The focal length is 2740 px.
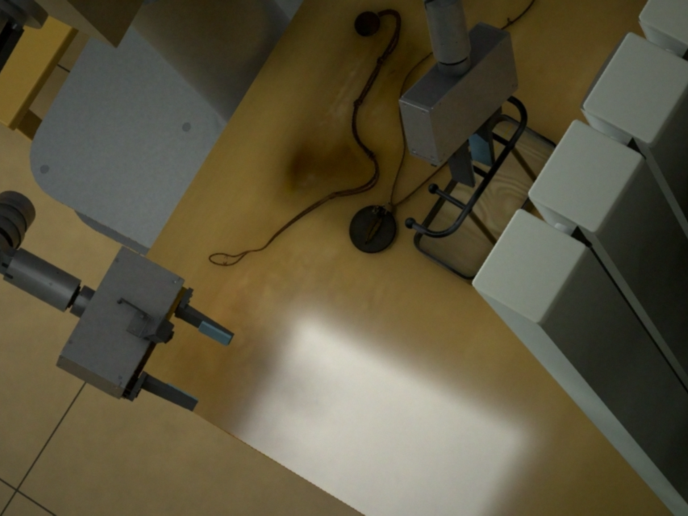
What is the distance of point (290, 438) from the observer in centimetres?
333.0

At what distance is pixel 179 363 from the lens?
339.2 centimetres

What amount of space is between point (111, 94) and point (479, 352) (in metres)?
0.83

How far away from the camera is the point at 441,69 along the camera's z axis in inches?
119.79

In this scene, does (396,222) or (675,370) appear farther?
(396,222)

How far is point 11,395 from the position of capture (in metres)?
4.26

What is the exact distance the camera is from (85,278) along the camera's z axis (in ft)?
14.03

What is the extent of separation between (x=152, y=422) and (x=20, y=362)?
0.796ft

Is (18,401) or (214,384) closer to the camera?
(214,384)

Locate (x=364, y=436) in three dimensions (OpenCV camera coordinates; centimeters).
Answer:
(2.5, 21.5, 330.6)

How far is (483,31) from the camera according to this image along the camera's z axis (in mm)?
3087

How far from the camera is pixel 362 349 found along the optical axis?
333.5 cm

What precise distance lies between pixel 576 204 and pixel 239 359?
1394mm

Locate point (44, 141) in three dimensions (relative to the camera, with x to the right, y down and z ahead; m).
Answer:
(-0.424, -0.165, 3.883)

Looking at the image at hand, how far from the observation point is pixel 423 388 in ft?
10.84

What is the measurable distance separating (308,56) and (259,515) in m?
0.92

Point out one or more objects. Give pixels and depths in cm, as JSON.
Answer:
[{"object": "dark brown cord necklace", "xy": [368, 19], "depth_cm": 343.5}]

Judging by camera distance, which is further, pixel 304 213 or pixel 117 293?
pixel 304 213
